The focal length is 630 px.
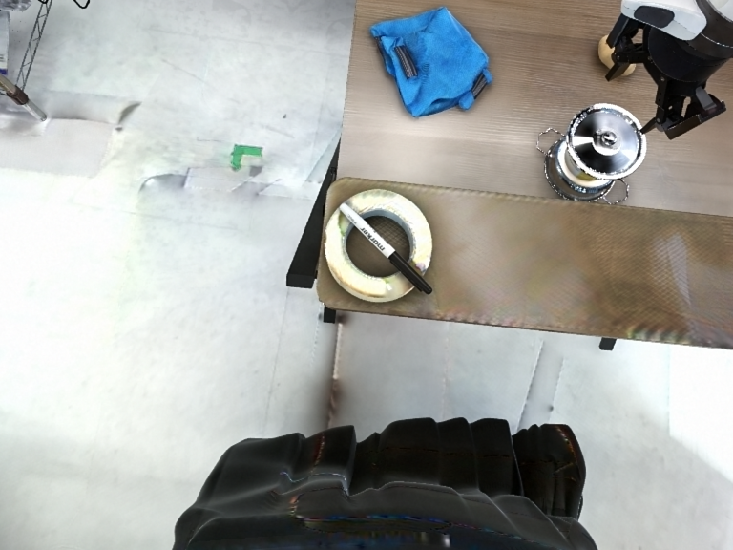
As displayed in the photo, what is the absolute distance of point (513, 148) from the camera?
858mm

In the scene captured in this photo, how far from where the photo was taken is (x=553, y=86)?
877 millimetres

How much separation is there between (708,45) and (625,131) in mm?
242

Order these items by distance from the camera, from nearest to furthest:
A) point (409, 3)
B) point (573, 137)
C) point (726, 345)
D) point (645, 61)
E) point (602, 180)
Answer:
point (645, 61), point (726, 345), point (573, 137), point (602, 180), point (409, 3)

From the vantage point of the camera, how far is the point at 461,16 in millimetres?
894

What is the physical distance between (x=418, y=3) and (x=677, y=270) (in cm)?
50.9

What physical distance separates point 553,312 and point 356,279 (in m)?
0.219

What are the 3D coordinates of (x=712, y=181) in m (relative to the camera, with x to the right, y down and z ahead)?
(0.472, -0.127, 0.856)

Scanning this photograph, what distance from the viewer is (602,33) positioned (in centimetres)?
89.5

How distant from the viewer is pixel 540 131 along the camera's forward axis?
864 mm

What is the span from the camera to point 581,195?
82.9 centimetres

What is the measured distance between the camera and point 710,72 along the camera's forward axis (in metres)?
0.580

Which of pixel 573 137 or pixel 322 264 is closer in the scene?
pixel 322 264

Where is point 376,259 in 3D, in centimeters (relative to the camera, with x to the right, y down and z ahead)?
(1.1, -1.7, 69.3)

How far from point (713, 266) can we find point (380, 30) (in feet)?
1.729

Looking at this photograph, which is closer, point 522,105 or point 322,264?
point 322,264

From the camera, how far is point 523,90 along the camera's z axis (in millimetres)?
875
